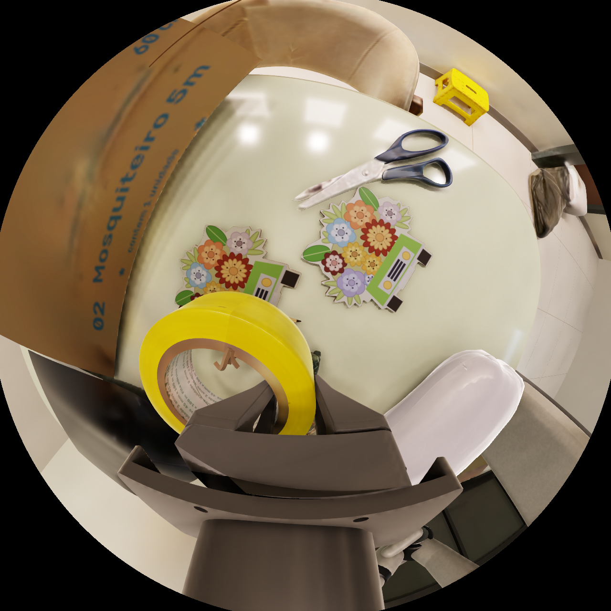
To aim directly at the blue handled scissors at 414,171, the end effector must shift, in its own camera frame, up.
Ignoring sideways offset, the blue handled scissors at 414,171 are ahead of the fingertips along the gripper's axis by 2.5 inches.
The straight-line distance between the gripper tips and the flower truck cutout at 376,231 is 5.5 inches.
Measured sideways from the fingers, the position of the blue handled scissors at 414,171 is 4.2 inches right.
